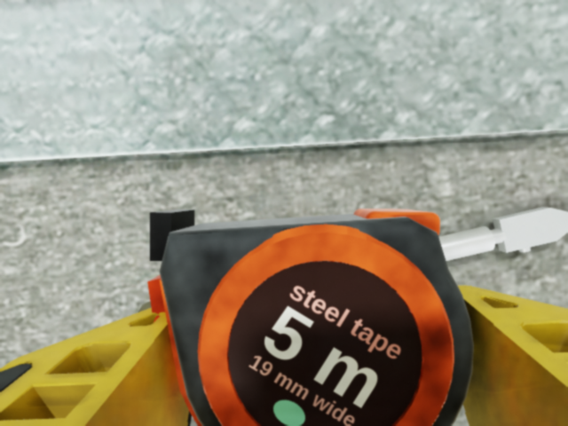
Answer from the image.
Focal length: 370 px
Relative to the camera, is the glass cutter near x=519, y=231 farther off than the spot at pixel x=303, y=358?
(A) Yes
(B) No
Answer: A
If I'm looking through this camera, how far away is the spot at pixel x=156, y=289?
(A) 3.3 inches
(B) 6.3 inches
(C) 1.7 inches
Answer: A
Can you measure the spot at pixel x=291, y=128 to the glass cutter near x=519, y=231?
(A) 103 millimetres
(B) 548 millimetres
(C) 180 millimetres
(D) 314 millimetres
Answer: A
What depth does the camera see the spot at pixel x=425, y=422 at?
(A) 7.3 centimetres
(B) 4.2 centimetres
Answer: A
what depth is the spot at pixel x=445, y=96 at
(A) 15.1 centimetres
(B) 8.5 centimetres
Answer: A
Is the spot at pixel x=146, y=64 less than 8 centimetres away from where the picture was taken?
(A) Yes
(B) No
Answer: B
